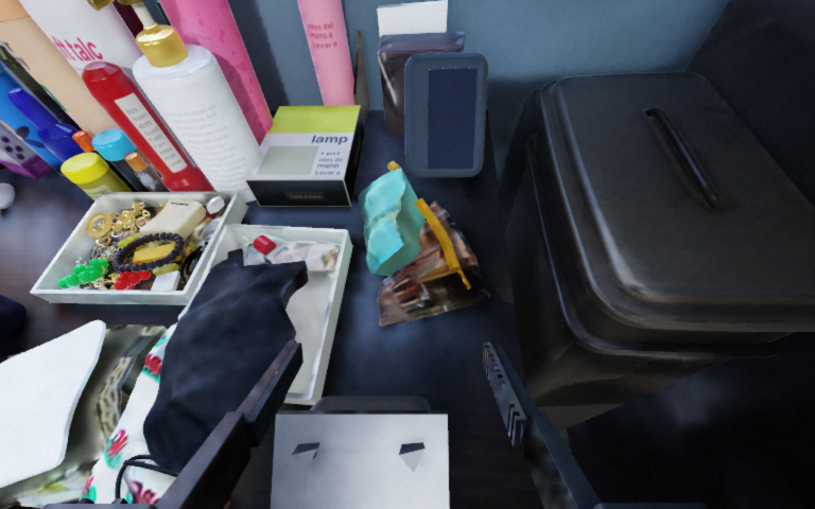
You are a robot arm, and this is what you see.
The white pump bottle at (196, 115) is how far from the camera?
0.319 m
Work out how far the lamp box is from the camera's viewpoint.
0.382 m
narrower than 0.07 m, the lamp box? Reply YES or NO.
NO
